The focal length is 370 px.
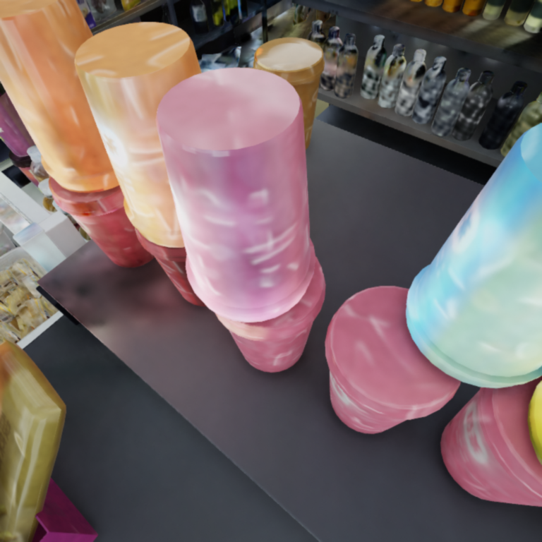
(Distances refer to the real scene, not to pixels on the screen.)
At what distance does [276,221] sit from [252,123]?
0.153 ft

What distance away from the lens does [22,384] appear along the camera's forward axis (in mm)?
251

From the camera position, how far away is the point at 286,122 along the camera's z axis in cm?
15.2

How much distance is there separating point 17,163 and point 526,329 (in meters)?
0.983

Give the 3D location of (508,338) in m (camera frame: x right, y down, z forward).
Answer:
(0.110, 0.031, 0.170)

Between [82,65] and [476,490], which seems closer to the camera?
[82,65]

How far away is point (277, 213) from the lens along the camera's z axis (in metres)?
0.175

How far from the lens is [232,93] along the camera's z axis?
0.166 metres

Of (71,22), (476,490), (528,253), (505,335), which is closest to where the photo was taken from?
(528,253)

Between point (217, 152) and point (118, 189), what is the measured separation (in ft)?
0.710

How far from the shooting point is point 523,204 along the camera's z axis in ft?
0.443

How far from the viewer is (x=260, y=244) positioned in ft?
0.609

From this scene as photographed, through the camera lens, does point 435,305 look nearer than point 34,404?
Yes

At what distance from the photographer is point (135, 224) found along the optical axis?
275 mm

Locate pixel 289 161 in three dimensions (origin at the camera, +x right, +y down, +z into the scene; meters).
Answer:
(0.008, -0.048, 0.160)

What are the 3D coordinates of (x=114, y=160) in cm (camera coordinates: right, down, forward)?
(-9.9, -7.0, 23.4)

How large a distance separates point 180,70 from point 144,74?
0.020 meters

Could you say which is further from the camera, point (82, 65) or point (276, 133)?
point (82, 65)

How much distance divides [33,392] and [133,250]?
179 mm

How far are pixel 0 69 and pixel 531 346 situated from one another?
35.1 centimetres

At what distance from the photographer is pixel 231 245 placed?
0.603 feet

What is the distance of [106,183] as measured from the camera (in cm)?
31.3

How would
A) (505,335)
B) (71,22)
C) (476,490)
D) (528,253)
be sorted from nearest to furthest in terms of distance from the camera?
(528,253) → (505,335) → (71,22) → (476,490)
